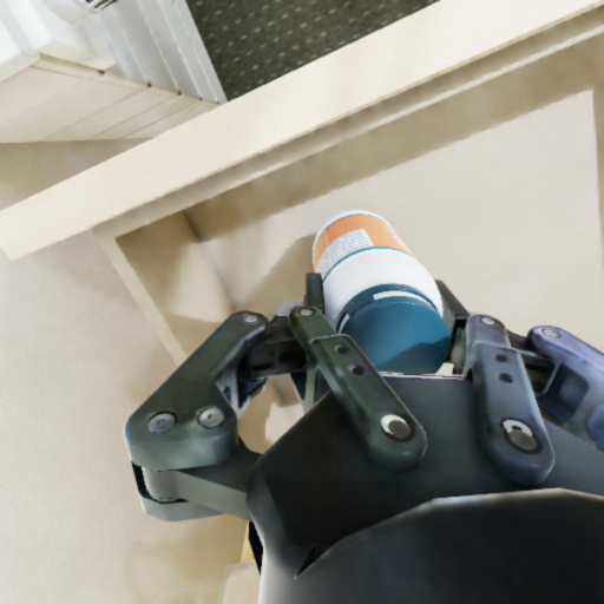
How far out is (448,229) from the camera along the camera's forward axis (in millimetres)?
247

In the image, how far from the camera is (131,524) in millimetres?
294

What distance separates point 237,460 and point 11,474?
230mm

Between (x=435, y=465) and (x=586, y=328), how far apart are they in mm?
279

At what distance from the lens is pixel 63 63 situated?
20.1cm

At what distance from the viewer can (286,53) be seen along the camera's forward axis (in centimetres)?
67.2

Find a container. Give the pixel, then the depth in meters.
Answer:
(373, 249), 0.147 meters

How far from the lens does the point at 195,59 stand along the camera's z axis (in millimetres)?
461

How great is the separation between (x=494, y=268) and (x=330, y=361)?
0.215 meters

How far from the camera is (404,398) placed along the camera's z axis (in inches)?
3.54

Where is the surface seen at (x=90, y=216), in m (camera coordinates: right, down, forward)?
(-0.083, -0.034, 0.142)

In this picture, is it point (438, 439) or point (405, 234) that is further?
point (405, 234)

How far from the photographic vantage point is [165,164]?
132 millimetres

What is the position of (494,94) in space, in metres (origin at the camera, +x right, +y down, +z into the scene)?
(0.114, -0.122, 0.213)

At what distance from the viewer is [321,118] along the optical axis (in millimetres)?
124

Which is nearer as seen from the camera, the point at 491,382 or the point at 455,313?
the point at 491,382

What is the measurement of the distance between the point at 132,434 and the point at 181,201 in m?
0.111

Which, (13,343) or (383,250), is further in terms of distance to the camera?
(13,343)
